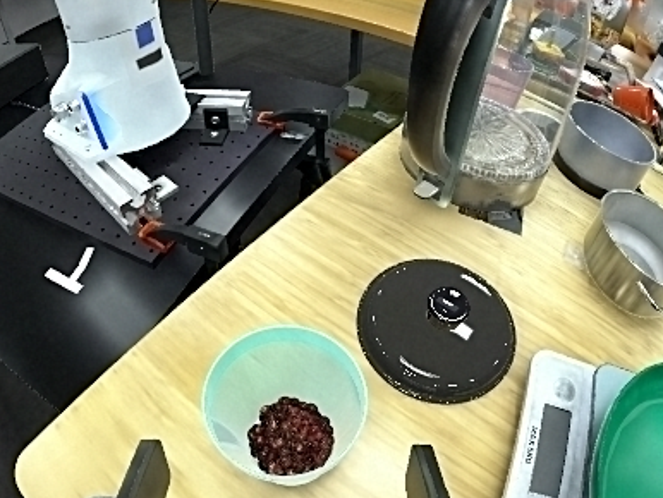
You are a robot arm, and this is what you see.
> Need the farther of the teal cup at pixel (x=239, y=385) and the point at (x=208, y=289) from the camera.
The point at (x=208, y=289)
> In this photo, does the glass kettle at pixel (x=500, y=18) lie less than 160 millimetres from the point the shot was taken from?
Nope
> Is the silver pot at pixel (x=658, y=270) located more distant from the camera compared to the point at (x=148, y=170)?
Nope
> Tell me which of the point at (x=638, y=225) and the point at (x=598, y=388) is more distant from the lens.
The point at (x=638, y=225)
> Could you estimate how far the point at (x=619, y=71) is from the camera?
944 millimetres
